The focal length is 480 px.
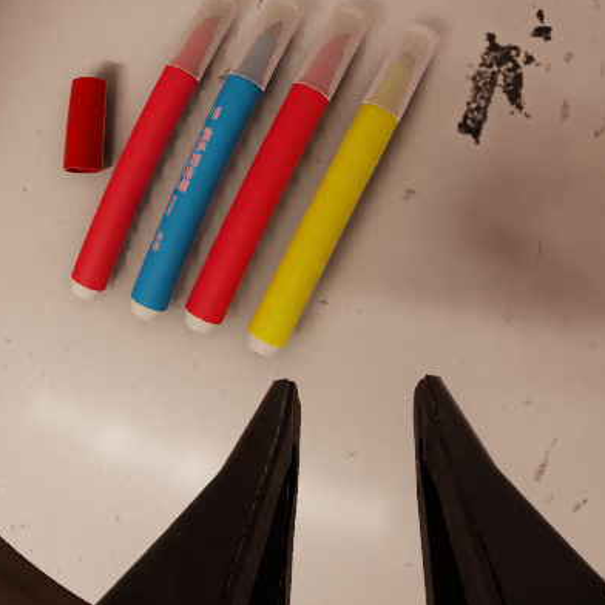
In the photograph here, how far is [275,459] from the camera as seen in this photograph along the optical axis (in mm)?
78

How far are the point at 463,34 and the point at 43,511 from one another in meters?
0.304

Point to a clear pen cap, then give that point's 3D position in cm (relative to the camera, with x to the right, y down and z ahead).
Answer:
[264,34], at (-1.6, -9.6, 15.3)

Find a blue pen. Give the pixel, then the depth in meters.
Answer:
[184,202], 0.166 meters

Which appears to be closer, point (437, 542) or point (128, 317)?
point (437, 542)

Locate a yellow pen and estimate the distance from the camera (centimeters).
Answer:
[321,219], 16.0 centimeters

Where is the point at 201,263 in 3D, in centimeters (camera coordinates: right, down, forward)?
(-4.0, -1.5, 18.4)

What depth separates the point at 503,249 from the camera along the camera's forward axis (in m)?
0.169

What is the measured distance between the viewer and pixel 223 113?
15.9 cm

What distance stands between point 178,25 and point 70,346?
0.483 ft

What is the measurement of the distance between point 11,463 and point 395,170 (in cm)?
23.9

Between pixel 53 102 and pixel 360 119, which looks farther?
pixel 53 102

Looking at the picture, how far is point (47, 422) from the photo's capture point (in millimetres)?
205

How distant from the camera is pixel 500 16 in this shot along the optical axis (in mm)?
155

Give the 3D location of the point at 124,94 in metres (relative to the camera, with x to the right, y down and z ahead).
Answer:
(-0.078, -0.085, 0.179)

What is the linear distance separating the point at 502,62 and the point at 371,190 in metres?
0.075

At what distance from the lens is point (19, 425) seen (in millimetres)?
209

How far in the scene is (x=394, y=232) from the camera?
173mm

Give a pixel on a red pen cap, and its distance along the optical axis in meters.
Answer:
(90,99), 0.166 meters

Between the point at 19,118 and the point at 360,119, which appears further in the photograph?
the point at 19,118

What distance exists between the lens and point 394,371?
18.1cm
